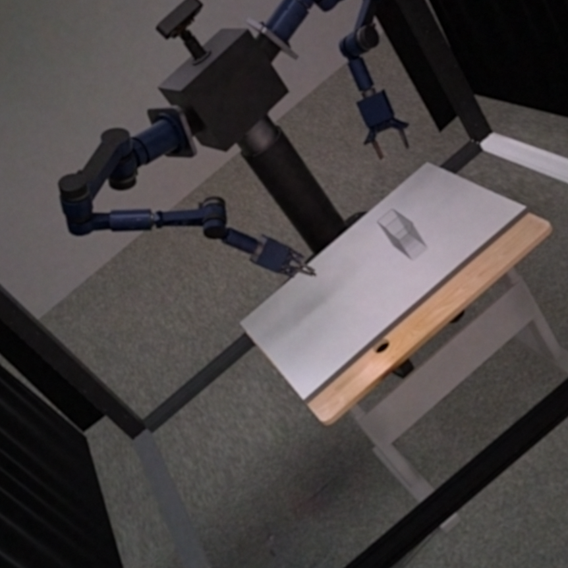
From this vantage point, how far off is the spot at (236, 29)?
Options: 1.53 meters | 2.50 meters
2.50 meters
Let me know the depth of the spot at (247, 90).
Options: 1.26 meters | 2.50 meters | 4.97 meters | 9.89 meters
2.50 meters
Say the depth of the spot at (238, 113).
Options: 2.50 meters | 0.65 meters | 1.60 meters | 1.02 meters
2.50 meters
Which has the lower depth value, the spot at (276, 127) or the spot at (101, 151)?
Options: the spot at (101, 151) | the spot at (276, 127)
the spot at (101, 151)
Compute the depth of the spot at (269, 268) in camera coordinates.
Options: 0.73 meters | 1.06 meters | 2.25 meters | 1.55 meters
2.25 meters
